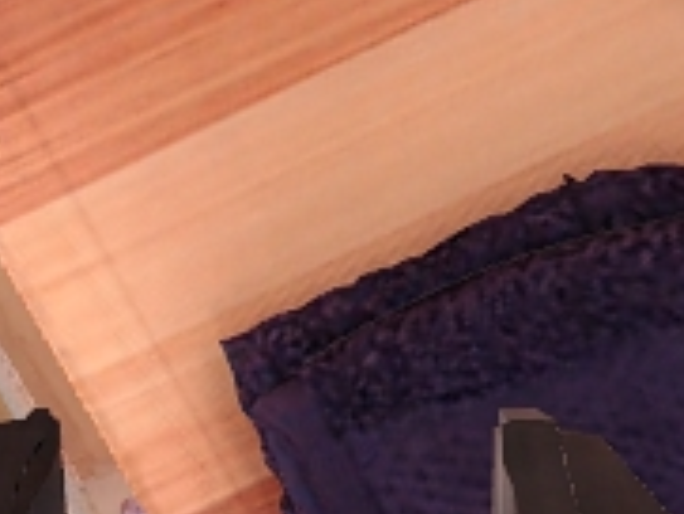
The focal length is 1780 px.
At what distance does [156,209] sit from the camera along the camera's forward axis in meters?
0.287

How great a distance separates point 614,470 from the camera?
0.196m

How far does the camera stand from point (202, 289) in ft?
0.956

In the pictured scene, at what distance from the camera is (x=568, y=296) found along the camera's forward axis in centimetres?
27.9

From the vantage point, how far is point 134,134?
0.927 feet

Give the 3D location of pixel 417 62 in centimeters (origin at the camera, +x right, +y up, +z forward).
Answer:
(1.2, 3.1, 28.1)

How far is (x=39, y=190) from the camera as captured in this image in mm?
285

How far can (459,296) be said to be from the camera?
0.279 metres

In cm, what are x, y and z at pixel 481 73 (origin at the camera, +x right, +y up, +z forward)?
(2.2, 2.9, 28.2)

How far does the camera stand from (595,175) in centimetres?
28.4

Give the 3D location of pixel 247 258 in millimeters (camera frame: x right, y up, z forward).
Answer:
(-15, 0, 290)

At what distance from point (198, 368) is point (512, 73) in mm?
71

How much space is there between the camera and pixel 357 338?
28.2cm
